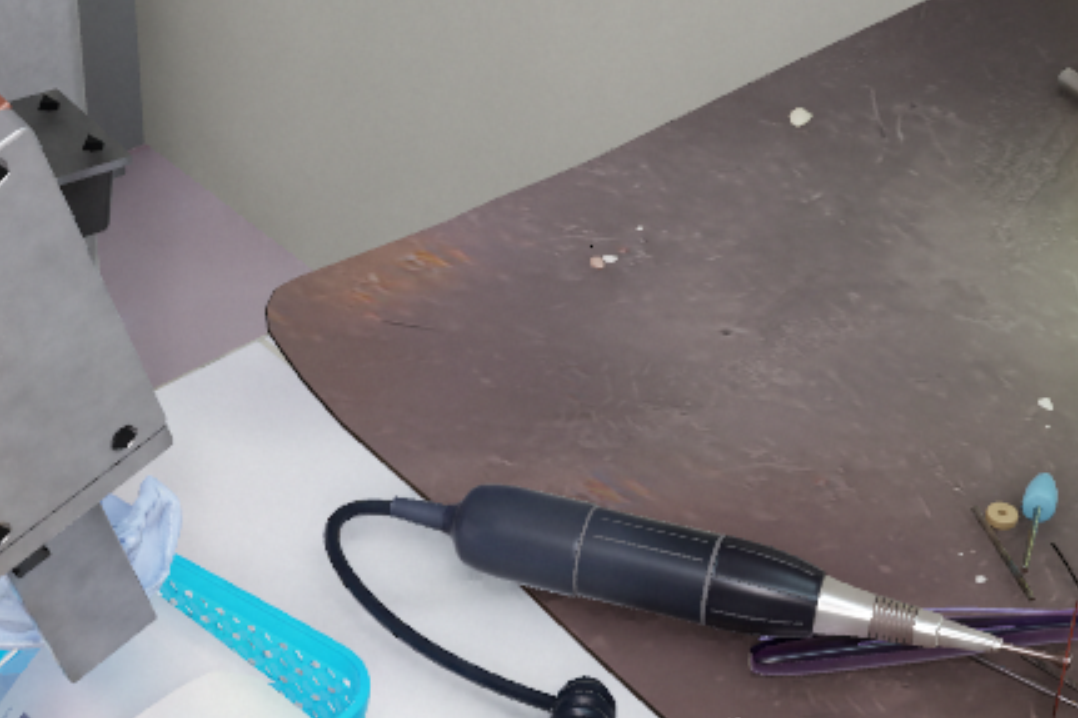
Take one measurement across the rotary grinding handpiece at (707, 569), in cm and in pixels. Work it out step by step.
Real size ≈ 19.0 cm
Edge pixels: (431, 500), (1070, 661)
Size in the image = sqrt((1070 - 431)^2 + (661 - 500)^2) = 659 px
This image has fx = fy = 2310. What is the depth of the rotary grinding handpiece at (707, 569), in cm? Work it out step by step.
Depth = focal length * real size / size in the image = 2310 * 19.0 / 659 = 66.6 cm
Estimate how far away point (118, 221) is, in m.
2.219
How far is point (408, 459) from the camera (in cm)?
74.2
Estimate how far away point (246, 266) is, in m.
2.164
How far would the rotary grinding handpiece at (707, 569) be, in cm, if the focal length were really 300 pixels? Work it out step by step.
Depth = focal length * real size / size in the image = 300 * 19.0 / 659 = 8.6 cm
